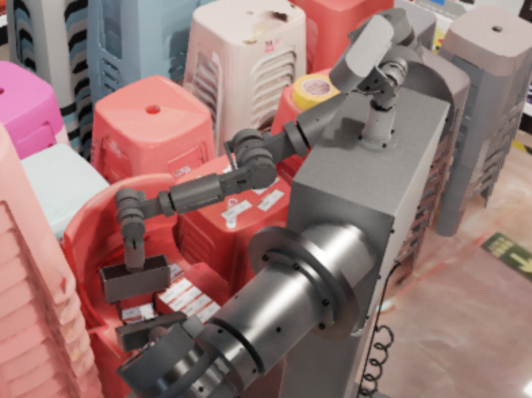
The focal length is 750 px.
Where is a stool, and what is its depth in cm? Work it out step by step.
Location: (191, 123)
Edge pixels: (92, 133), (210, 117)
Size in the image = sqrt((210 - 92)^2 + (133 - 117)^2) = 119 px
Real size ≈ 37.2 cm
Distance = focal length * real size / size in the image = 750 * 37.2 / 119 = 234.5 cm
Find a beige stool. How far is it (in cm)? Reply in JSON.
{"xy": [229, 27], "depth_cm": 223.7}
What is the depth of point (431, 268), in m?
3.072
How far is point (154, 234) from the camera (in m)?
2.025
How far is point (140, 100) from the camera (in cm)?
228.2
